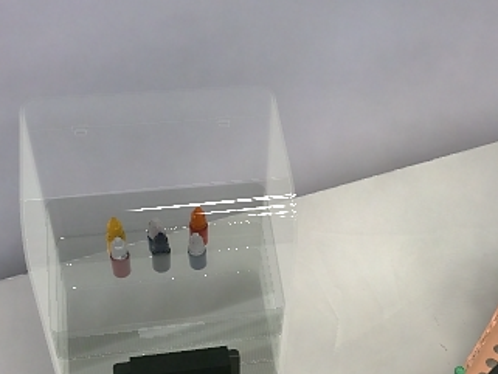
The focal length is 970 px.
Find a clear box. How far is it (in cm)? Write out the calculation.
Pixel: (174, 266)
Edges: (25, 258), (297, 230)
Size in pixels = √((297 - 25)² + (258 - 230)²) = 273 px
Actual size ≈ 24.9 cm
Depth = focal length × actual size / size in pixels = 970 × 24.9 / 273 = 88.5 cm
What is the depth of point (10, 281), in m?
1.198
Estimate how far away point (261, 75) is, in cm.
115.4
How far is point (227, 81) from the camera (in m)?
1.137
